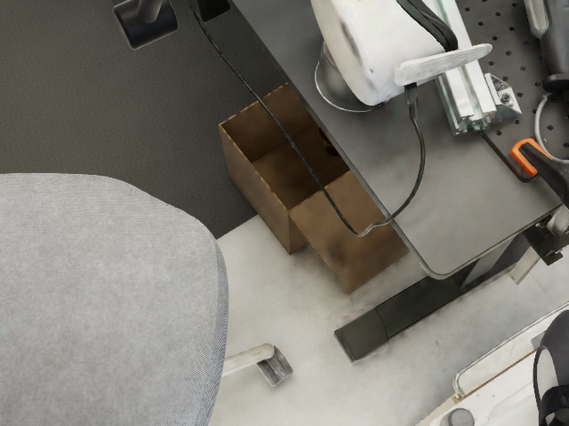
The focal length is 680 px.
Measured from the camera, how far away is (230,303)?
1.40 m

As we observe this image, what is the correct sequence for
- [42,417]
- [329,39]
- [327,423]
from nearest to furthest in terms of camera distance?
[329,39] → [42,417] → [327,423]

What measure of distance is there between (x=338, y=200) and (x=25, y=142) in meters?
0.76

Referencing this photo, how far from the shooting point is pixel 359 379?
1334 mm

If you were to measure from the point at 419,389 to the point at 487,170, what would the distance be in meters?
0.71

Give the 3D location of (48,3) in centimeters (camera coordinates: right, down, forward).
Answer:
(-59.4, -52.9, 171.9)

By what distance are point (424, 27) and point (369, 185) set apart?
17.9 cm

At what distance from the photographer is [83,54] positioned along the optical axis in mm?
1653

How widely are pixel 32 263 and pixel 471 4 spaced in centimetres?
65.8

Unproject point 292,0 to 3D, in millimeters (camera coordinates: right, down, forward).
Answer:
(9, -260, 832)

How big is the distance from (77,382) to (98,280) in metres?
0.14

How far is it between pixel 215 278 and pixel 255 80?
813 mm

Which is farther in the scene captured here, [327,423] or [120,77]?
[120,77]

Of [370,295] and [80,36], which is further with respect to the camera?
[80,36]

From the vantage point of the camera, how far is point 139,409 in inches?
33.30

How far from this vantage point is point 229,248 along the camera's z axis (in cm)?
144.9

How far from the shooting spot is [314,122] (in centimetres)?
155.4

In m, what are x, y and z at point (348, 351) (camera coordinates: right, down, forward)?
(0.123, 0.267, 1.317)

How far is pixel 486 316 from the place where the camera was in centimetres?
137.8

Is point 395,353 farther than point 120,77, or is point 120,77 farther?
point 120,77

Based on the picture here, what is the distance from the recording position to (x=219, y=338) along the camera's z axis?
877mm

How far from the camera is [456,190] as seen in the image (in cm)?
72.3

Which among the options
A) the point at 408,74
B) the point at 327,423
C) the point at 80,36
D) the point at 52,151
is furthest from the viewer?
the point at 80,36
